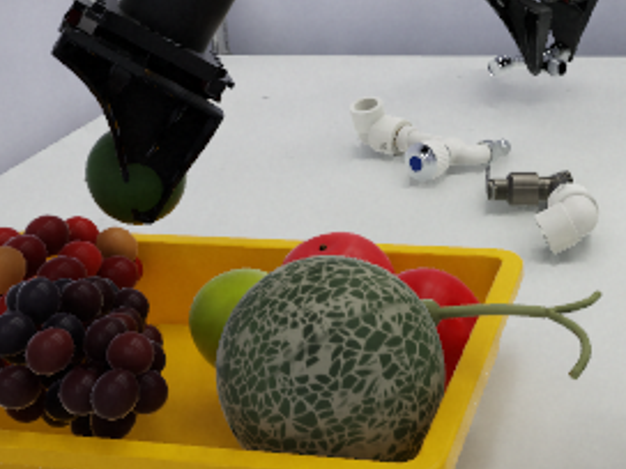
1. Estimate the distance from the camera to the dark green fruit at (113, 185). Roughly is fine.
67 cm.
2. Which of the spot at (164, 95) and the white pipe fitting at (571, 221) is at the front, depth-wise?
The spot at (164, 95).
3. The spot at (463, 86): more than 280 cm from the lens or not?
No.
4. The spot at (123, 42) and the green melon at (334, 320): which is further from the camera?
The spot at (123, 42).
